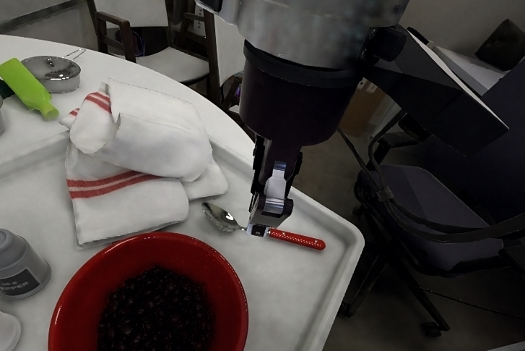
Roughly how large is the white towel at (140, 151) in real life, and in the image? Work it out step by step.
Actual size ≈ 20.1 cm
Opposite edges: (65, 171), (207, 134)
Size in pixels = √((207 - 65)² + (171 - 134)²) = 147 px
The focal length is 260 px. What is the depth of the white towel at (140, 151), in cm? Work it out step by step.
Distance from the camera = focal length · actual size / size in pixels = 260 · 20.1 / 147 = 35.6 cm
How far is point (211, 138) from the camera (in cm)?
45.5
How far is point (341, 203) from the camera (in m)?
1.629
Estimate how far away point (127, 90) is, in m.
0.408
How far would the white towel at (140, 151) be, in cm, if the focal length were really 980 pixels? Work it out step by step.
Distance from the camera = focal length · actual size / size in pixels = 980 · 20.1 / 147 = 134.0 cm
